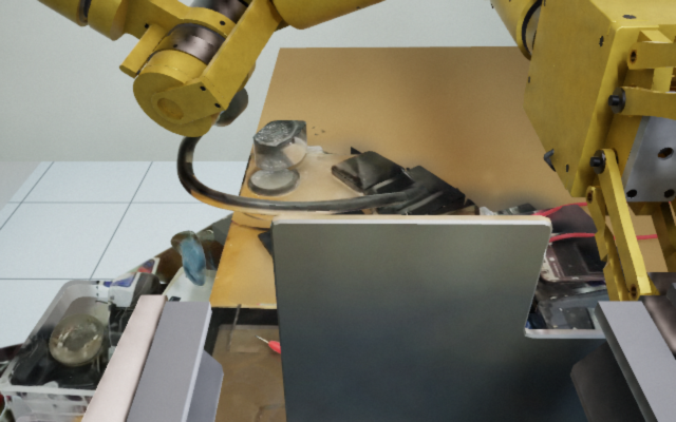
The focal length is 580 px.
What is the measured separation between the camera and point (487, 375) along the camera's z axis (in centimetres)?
13.0

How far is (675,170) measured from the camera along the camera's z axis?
0.230 metres

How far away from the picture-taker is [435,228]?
0.345 feet

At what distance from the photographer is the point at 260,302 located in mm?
632

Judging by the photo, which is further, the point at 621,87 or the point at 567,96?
the point at 567,96

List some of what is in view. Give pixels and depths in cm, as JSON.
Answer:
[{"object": "grey faceted block", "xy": [290, 138], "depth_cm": 81.4}]

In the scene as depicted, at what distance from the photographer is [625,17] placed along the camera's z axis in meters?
0.230

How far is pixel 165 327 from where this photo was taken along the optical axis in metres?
0.094

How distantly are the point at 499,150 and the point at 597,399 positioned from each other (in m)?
0.816

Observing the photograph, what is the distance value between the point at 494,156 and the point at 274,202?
0.414 metres

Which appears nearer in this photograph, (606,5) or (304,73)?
(606,5)

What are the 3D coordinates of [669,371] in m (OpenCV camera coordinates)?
(0.050, 0.024, 0.087)

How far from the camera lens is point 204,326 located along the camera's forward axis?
0.095m

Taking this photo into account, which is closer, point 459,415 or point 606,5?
point 459,415

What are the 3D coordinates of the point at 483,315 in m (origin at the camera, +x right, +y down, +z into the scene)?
(0.030, 0.022, 0.118)

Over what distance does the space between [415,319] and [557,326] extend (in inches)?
19.04

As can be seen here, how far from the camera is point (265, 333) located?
0.589m

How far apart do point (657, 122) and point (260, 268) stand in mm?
515
